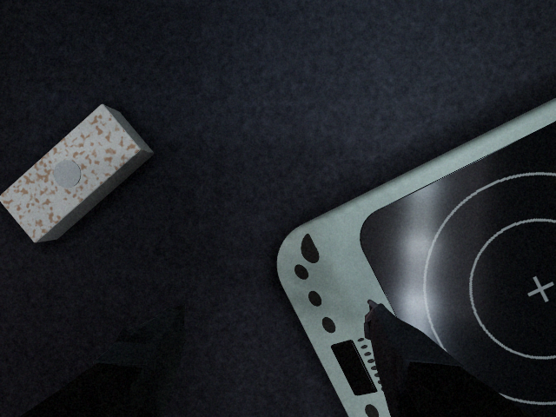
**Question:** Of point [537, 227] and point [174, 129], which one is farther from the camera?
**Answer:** point [174, 129]

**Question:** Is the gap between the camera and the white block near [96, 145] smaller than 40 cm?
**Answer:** yes

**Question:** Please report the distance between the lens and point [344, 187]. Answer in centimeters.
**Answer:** about 22.5 cm

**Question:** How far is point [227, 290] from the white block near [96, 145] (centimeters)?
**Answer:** about 10.0 cm

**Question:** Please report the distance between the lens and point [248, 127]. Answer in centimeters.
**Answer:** about 22.8 cm

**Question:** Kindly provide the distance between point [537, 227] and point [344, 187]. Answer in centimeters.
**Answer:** about 9.0 cm

